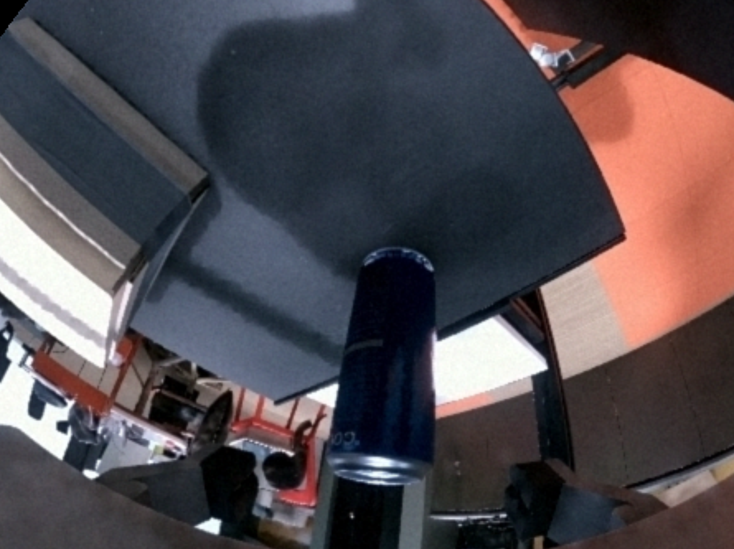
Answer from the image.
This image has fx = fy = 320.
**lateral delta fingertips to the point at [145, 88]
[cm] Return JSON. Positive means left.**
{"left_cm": 13.6}

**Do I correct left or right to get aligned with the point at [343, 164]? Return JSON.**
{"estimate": "left"}

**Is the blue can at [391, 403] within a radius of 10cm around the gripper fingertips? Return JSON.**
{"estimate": true}

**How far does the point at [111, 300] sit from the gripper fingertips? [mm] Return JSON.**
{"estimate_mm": 131}

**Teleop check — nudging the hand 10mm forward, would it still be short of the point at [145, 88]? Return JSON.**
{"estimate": true}

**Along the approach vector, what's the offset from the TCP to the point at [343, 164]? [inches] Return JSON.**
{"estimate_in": 2.9}

